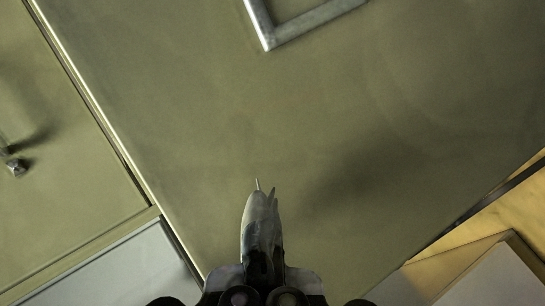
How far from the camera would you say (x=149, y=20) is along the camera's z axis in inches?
5.17

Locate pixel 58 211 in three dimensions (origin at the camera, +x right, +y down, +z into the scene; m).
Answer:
(-0.239, 0.065, 0.418)

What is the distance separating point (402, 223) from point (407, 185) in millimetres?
21

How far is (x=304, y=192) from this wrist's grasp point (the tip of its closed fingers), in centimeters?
2.2

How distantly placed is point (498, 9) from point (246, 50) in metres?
0.150

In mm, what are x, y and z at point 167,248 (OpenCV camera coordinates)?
(-279, 256, 997)

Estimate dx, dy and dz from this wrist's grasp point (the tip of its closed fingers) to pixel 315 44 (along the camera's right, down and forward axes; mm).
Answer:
(21, -66, 5)

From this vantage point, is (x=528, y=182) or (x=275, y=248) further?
(x=528, y=182)

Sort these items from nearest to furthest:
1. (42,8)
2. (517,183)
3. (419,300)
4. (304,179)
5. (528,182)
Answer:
(42,8) < (304,179) < (517,183) < (528,182) < (419,300)

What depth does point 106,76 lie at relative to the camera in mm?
128

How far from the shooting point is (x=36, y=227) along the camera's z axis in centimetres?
41.1

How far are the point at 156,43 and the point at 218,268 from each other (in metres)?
0.081

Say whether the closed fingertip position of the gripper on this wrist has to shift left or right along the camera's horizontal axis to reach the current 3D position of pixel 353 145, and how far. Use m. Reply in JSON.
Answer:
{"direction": "right", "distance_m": 0.040}

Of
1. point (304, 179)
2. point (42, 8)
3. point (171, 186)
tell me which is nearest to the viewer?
point (42, 8)

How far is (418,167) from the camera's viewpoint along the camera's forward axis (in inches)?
7.68

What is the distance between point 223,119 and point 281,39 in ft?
0.131

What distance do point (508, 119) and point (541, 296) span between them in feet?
1.449

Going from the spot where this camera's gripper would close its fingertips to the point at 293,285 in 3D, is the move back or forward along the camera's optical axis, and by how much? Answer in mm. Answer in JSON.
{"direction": "back", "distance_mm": 44}

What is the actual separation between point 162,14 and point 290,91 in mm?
58

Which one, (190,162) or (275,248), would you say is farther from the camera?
(190,162)

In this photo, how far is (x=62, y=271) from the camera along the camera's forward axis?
1.405 feet

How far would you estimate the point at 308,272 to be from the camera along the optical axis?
0.115 m

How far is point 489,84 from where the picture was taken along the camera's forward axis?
0.209 m

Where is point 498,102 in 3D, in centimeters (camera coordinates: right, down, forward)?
(13.0, -2.9, 21.5)

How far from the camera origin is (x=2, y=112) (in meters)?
0.384

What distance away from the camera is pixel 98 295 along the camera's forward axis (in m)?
0.935

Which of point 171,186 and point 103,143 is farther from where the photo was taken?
point 103,143
